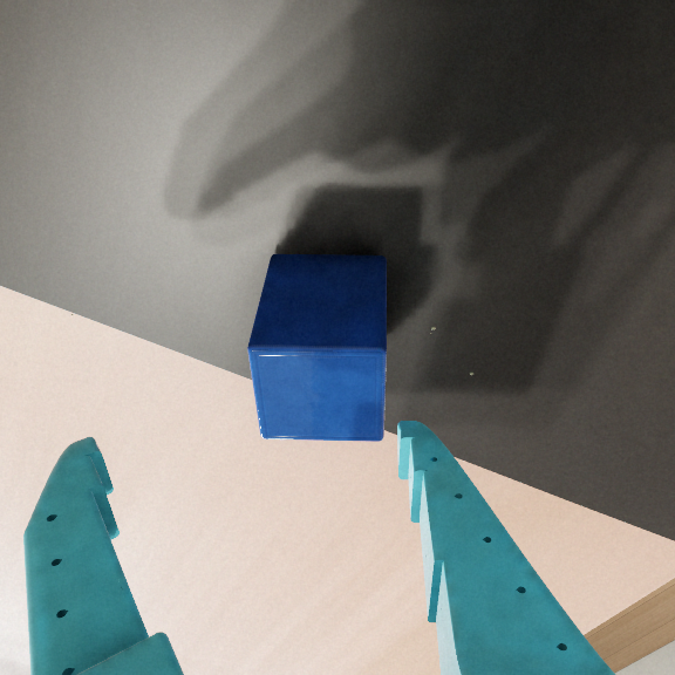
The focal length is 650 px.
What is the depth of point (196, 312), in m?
0.174
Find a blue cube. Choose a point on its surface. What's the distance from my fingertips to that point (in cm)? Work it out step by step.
Where the fingertips would meet: at (322, 421), depth ≈ 13.7 cm
Blue cube: at (302, 389), depth ≈ 14.0 cm
Ahead = object depth − fingertip depth = 14.0 − 13.7 = 0.3 cm
Right of the fingertips ≈ -0.4 cm
Down from the fingertips ≈ -0.7 cm
Distance = √(ahead² + right² + down²) = √(0.3² + (-0.4)² + (-0.7)²) = 0.9 cm
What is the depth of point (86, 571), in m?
0.098
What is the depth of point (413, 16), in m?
0.126
